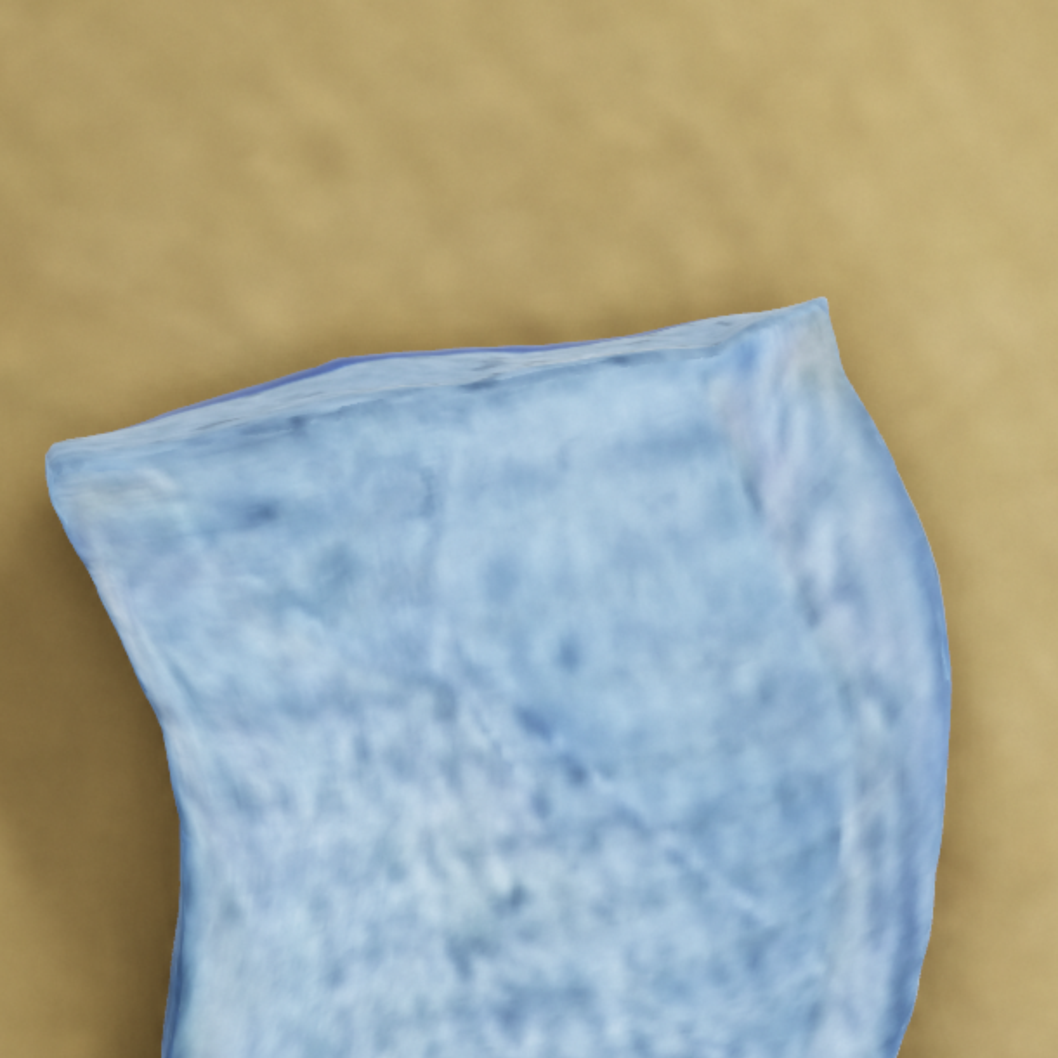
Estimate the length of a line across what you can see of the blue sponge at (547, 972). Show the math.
Actual size ≈ 6.0 cm
Edge pixels: (164, 1021), (931, 924)
Apparent size = √((931 − 164)² + (1021 − 924)²) = 773 px
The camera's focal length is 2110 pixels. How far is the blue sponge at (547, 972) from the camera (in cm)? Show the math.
Distance from the camera = focal length × actual size ÷ apparent size = 2110 × 6.0 ÷ 773 = 16.4 cm
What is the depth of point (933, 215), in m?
0.18
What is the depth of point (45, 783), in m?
0.19
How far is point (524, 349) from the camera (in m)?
0.18
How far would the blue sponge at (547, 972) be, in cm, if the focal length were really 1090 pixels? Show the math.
Distance from the camera = focal length × actual size ÷ apparent size = 1090 × 6.0 ÷ 773 = 8.5 cm
